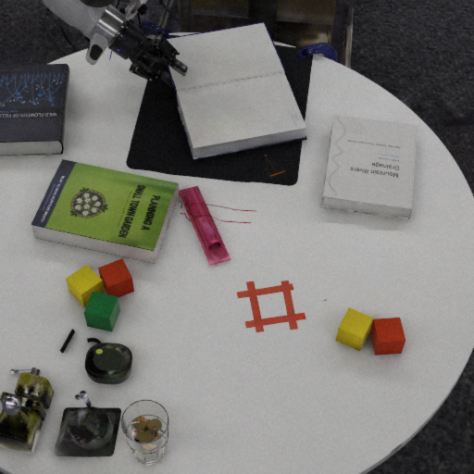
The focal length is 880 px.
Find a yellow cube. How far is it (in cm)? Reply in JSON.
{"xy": [360, 329], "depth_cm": 160.2}
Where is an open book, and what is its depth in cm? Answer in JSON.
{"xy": [239, 99], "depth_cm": 195.4}
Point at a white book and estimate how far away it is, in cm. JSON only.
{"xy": [365, 149], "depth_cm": 187.4}
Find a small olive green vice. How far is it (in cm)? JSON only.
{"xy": [19, 409], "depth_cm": 144.6}
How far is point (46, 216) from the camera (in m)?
1.750
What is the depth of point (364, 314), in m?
1.620
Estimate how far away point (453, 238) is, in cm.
178.6
